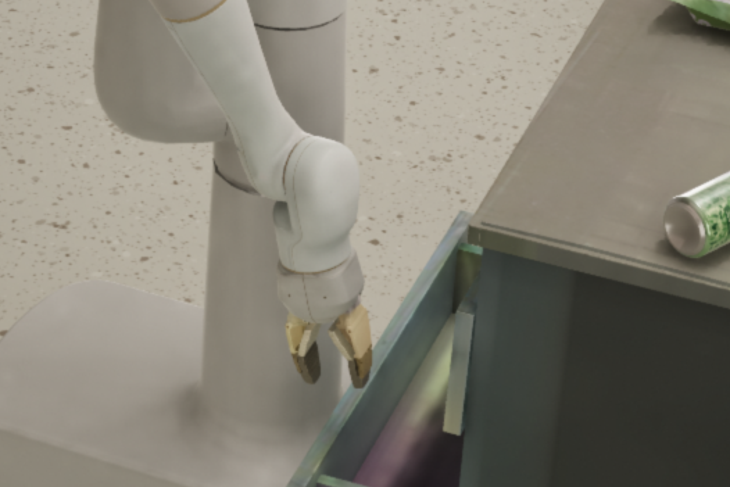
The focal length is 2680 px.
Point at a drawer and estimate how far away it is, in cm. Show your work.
Location: (455, 397)
Edge pixels: (453, 434), (469, 287)
Apparent size = √((469 - 453)² + (434 - 287)²) = 148 px
Actual size ≈ 16.4 cm
Distance = focal length · actual size / apparent size = 2680 · 16.4 / 148 = 297.0 cm
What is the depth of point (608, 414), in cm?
279.3
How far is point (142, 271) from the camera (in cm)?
412.1
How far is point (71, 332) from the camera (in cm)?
350.7
